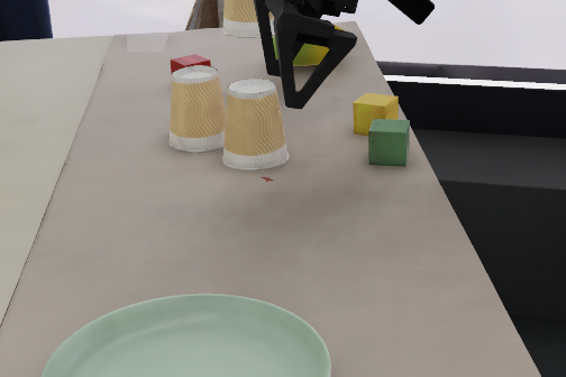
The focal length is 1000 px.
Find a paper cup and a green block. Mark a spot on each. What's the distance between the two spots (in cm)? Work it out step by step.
Paper cup: at (190, 84), depth ≈ 108.5 cm
Green block: at (391, 139), depth ≈ 103.3 cm
Gap across the image ≈ 21.9 cm
Depth gap = 108.5 - 103.3 = 5.2 cm
Distance = sqrt(gap across the image^2 + depth gap^2) = sqrt(21.9^2 + 5.2^2) = 22.5 cm
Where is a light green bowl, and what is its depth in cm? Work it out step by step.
Location: (115, 366)
Opposite edges: (41, 372), (329, 372)
Apparent size = 329 - 41 = 288 px
Actual size ≈ 19.0 cm
Distance = focal length * actual size / apparent size = 1000 * 19.0 / 288 = 66.0 cm
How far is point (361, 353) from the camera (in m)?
0.721
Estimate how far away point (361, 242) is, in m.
0.884
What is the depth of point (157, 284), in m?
0.830
